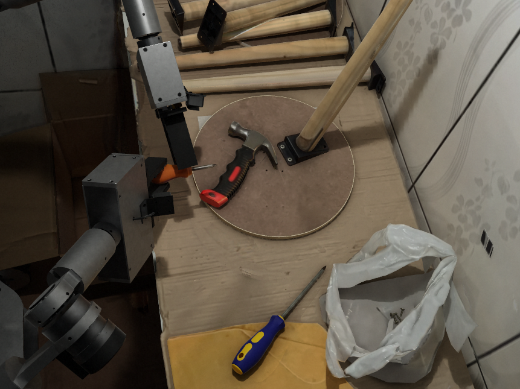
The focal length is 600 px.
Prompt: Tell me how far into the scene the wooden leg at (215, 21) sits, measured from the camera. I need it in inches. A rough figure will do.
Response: About 43 in

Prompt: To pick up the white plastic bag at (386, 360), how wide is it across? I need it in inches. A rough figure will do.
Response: About 8 in

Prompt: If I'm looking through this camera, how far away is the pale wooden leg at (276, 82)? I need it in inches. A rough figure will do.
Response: About 44 in

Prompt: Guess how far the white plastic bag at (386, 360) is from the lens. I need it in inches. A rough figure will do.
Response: About 31 in

